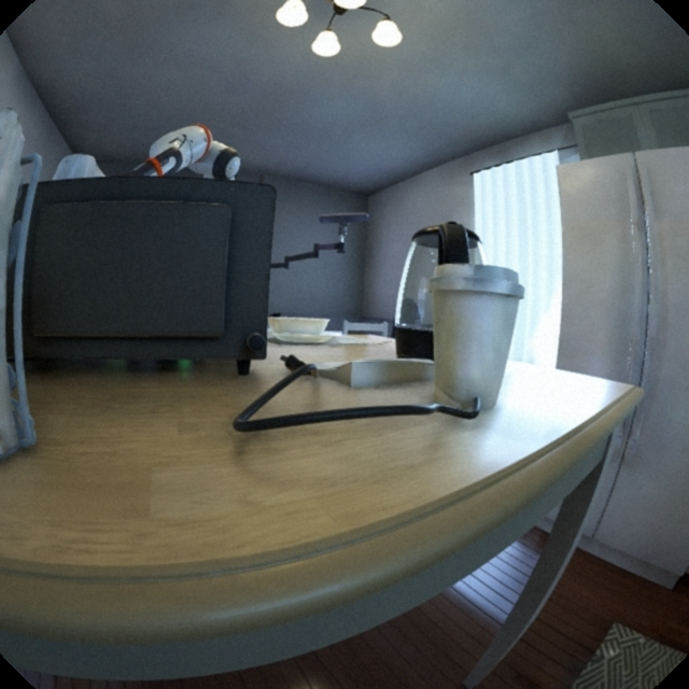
Is the white plate at x=300, y=338 less than 26 cm away from where the picture was taken?
Answer: nope
The white lidded paper cup at x=484, y=345 is less than 34 cm from camera, true?
Answer: yep
When you look at this picture and think about how far things are from the camera, which would you say is nearer, point x=296, y=682 or point x=148, y=183?
Answer: point x=148, y=183
point x=440, y=659 or the dark grey toaster oven at x=120, y=234 nearer to camera
Answer: the dark grey toaster oven at x=120, y=234
Is the white paper towel at x=360, y=376 or point x=412, y=564 the nearer one?
Answer: point x=412, y=564
what depth is point x=595, y=193 at
Measure in centimetres. Roughly is fine.
Answer: approximately 95 cm
In three-dimensional space, how far apart are the white paper towel at x=360, y=376 and point x=595, y=193? Measure in centimetres. Roughly is fine.
Answer: approximately 141 cm
